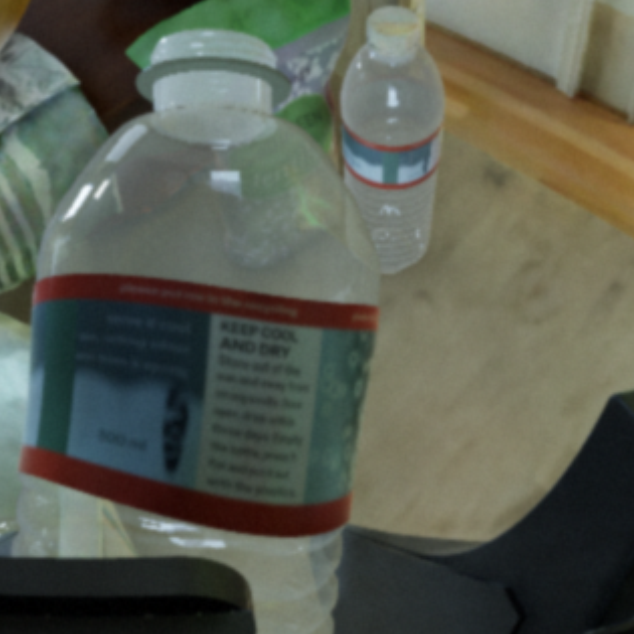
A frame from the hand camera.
How far would I have to move to get from the plastic bottle at column 137, row 327 to the surface at column 41, row 226 in a straight line? (in mm) Number only.

293

Depth check: which is nearer the camera, the surface at column 41, row 226 or the plastic bottle at column 137, row 327?

plastic bottle at column 137, row 327

Estimate the distance from the camera to the surface at column 616, row 473. (in mm) Number only.

61

Which one's nearer, the surface at column 427, row 546 or the surface at column 510, row 35?

surface at column 427, row 546

Compared with the surface at column 29, row 67, is the surface at column 236, row 417 farther from the camera?

No

Does the surface at column 113, row 119 sit beyond the 300 millimetres mark from the camera?

Yes

